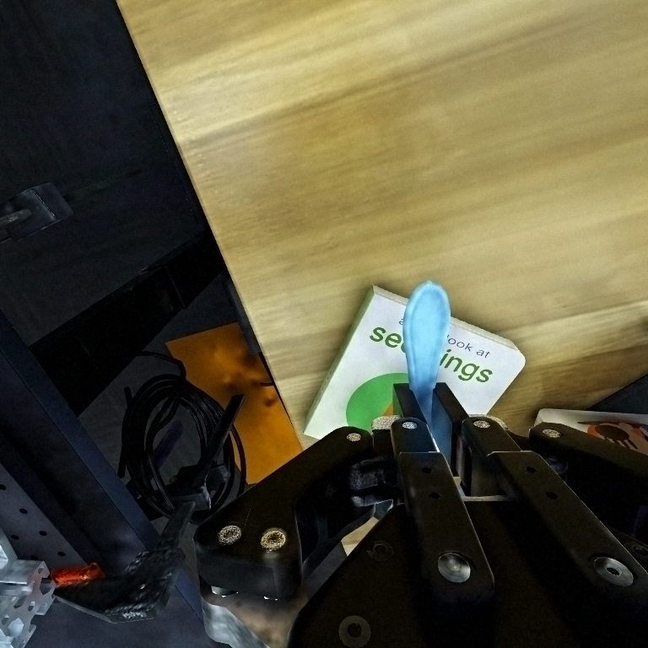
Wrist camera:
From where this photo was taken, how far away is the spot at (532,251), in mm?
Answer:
184 millimetres
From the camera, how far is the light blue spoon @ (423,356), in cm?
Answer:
15.2 centimetres
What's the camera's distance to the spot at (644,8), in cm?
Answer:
14.1 centimetres
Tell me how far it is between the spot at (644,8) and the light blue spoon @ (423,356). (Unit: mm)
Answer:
155 millimetres
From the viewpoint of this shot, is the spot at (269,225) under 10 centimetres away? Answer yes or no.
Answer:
no
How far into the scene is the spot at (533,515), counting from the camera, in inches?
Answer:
3.0 inches
